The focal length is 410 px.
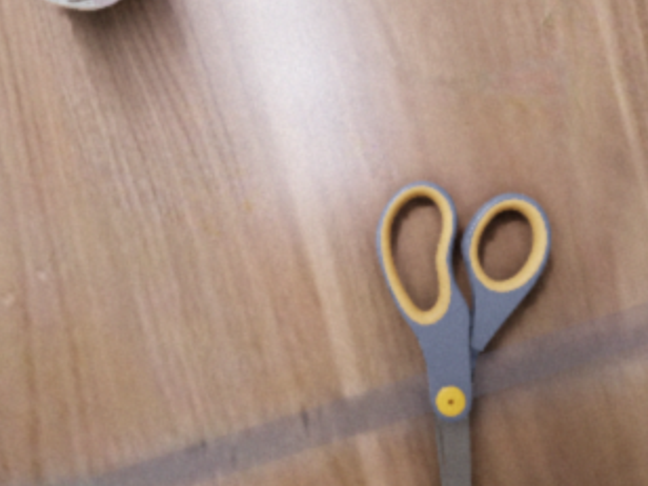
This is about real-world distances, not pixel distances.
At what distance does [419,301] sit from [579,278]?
0.082 meters

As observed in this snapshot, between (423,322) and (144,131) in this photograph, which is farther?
(144,131)

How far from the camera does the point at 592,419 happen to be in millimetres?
181

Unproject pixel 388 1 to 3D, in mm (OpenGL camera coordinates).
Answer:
(37, 124, -203)

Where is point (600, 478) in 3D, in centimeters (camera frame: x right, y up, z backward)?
(14.3, -12.0, -18.1)

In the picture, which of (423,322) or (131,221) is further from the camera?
(131,221)

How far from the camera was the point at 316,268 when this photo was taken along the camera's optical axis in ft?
0.703

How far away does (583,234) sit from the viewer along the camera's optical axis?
18.0cm

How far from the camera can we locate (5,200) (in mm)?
254

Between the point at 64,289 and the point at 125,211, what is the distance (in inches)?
2.06

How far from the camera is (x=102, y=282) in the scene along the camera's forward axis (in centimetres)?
24.2

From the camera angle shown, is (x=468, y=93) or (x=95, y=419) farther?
(x=95, y=419)

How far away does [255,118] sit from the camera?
8.69 inches

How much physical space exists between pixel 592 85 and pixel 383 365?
0.178 metres

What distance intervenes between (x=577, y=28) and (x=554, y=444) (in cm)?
21.2

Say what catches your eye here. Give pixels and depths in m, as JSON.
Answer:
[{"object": "scissors", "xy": [455, 329], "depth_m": 0.186}]

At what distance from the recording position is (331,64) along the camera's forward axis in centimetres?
21.0

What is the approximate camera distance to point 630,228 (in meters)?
0.175
